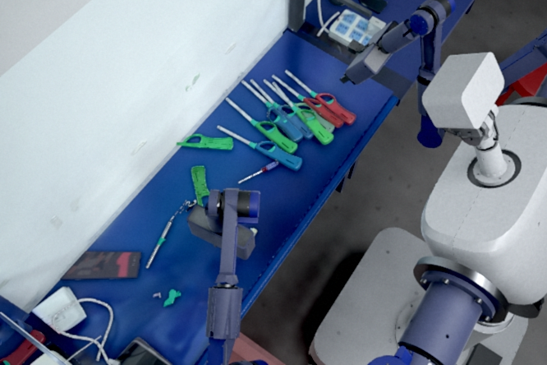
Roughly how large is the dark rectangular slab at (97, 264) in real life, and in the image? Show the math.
Physical span: about 16.7 cm
Edge pixels: (71, 265), (139, 264)
Apparent span = sqrt((139 - 71)^2 + (265 - 264)^2) = 68 px
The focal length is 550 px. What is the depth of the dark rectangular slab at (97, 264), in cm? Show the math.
Distance = focal length * physical span / apparent span = 550 * 16.7 / 68 = 135.1 cm
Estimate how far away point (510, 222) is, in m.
0.860
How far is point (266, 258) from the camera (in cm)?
144.3
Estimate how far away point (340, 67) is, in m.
1.736
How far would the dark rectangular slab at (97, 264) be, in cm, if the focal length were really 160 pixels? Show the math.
Distance = focal length * physical span / apparent span = 160 * 16.7 / 68 = 39.3 cm
